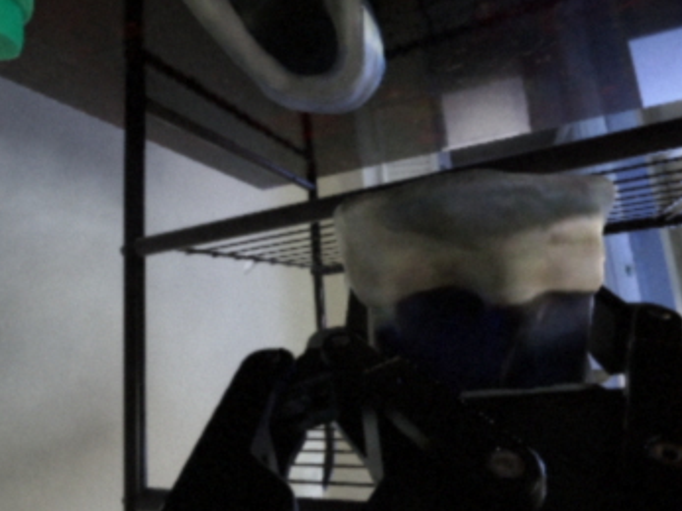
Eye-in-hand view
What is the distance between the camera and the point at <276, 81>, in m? 0.213
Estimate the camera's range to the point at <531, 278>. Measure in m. 0.103
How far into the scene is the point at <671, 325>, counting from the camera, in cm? 10.1
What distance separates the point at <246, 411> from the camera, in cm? 9.3
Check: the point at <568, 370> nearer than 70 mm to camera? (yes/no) No.
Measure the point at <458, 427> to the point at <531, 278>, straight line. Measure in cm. 4.7
